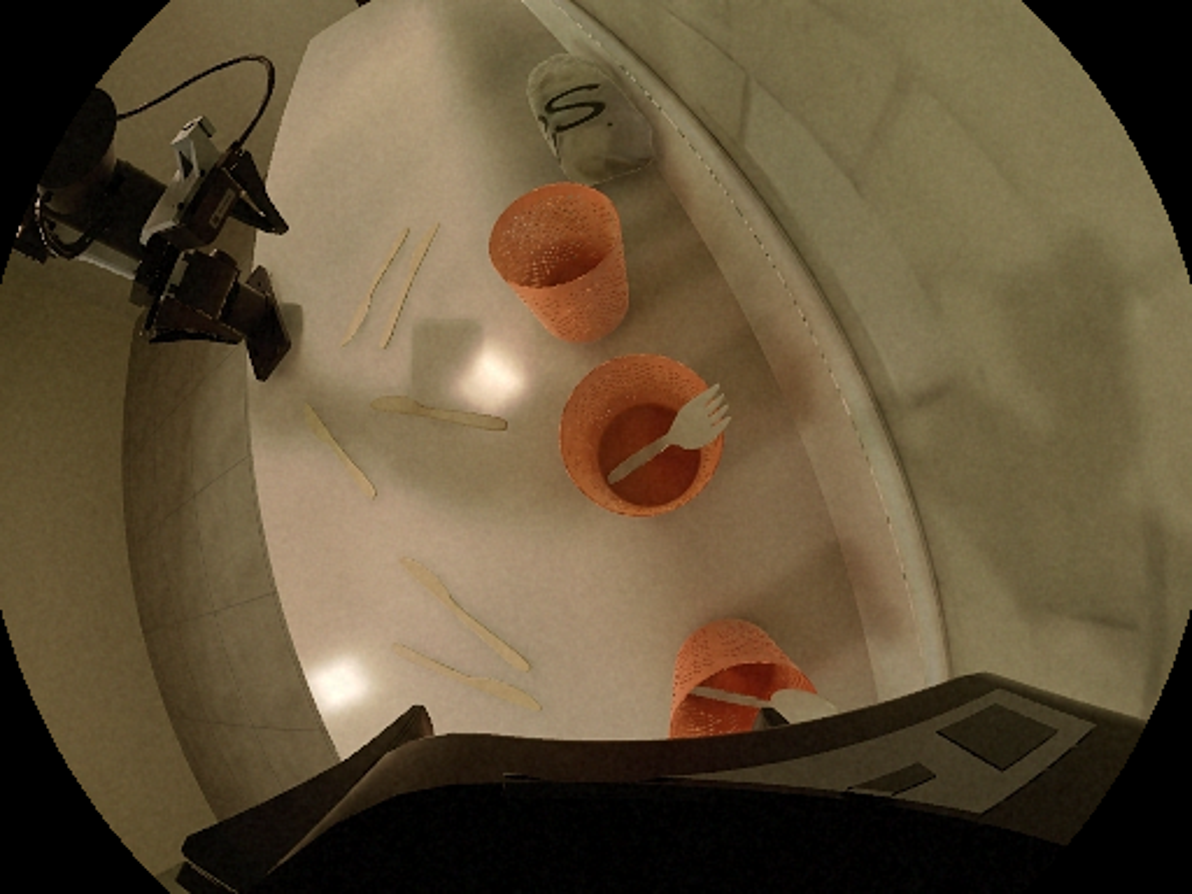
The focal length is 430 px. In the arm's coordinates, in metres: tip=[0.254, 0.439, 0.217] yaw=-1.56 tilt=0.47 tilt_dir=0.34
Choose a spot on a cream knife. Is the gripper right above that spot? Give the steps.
Cream knife: at (469, 620)
Spot straight below the gripper: (641, 588)
Gap right in the picture ≈ -0.149 m
Gap up in the picture ≈ -0.036 m
Picture right, in the arm's axes = (cos(yaw), sin(yaw)) = (cos(-1.56), sin(-1.56)) = (0.011, -1.000)
Picture up, in the arm's axes = (-sin(yaw), cos(yaw)) = (1.000, 0.011)
Move = gap right · picture right + gap up · picture up = -0.149 · (0.011, -1.000) + (-0.036) · (1.000, 0.011) = (-0.038, 0.149) m
New position = tip + move = (0.254, 0.439) + (-0.038, 0.149) = (0.216, 0.588) m
Length of the move = √((-0.038)² + 0.149²) = 0.154 m
Lined up (within 0.02 m)? 0.154 ≥ 0.02, so no
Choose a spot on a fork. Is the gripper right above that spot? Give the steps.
Fork: at (694, 436)
Spot straight below the gripper: (641, 588)
Gap right in the picture ≈ 0.038 m
Gap up in the picture ≈ 0.106 m
Picture right, in the arm's axes = (cos(yaw), sin(yaw)) = (cos(-1.56), sin(-1.56)) = (0.011, -1.000)
Picture up, in the arm's axes = (-sin(yaw), cos(yaw)) = (1.000, 0.011)
Move = gap right · picture right + gap up · picture up = 0.038 · (0.011, -1.000) + 0.106 · (1.000, 0.011) = (0.106, -0.037) m
New position = tip + move = (0.254, 0.439) + (0.106, -0.037) = (0.360, 0.402) m
Length of the move = √(0.106² + (-0.037)²) = 0.112 m
Lined up (within 0.02 m)? 0.112 ≥ 0.02, so no
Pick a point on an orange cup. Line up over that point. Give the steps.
Orange cup: at (573, 315)
Spot straight below the gripper: (641, 588)
Gap right in the picture ≈ -0.041 m
Gap up in the picture ≈ 0.203 m
Picture right, in the arm's axes = (cos(yaw), sin(yaw)) = (cos(-1.56), sin(-1.56)) = (0.011, -1.000)
Picture up, in the arm's axes = (-sin(yaw), cos(yaw)) = (1.000, 0.011)
Move = gap right · picture right + gap up · picture up = -0.041 · (0.011, -1.000) + 0.203 · (1.000, 0.011) = (0.203, 0.043) m
New position = tip + move = (0.254, 0.439) + (0.203, 0.043) = (0.457, 0.482) m
Length of the move = √(0.203² + 0.043²) = 0.208 m
Lined up before moving (within 0.02 m)? 0.208 ≥ 0.02, so no
